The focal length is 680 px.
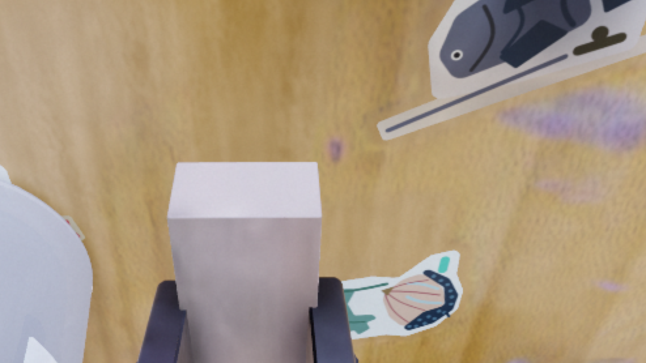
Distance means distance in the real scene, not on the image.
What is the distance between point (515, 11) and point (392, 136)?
49mm

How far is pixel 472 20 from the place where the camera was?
0.185 meters

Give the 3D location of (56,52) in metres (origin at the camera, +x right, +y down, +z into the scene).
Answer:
(-0.073, -0.035, 0.181)

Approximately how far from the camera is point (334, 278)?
0.415ft

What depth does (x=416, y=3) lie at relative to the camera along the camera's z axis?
181 millimetres

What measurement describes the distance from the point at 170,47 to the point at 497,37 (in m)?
0.089

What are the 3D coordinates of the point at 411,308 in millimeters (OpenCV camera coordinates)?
(33, 48, 258)

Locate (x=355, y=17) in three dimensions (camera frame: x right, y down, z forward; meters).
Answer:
(0.008, -0.044, 0.182)

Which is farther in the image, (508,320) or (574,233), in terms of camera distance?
(508,320)

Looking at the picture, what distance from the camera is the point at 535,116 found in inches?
8.16

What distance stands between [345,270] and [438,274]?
0.111ft

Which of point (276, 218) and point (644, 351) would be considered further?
point (644, 351)

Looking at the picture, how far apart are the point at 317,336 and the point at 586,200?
0.149 meters

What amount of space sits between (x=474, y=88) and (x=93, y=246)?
0.134m

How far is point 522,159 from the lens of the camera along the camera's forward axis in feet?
0.712

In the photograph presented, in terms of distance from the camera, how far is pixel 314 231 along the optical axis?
10.7 centimetres

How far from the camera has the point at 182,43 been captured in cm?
18.2

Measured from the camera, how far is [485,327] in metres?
0.268

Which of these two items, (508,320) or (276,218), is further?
(508,320)

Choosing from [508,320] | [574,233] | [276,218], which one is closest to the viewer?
[276,218]

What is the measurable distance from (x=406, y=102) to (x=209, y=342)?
0.104 metres

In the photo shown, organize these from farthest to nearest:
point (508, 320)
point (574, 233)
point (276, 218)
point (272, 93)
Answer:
point (508, 320) > point (574, 233) > point (272, 93) > point (276, 218)

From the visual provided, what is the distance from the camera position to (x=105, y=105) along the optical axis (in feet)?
0.630
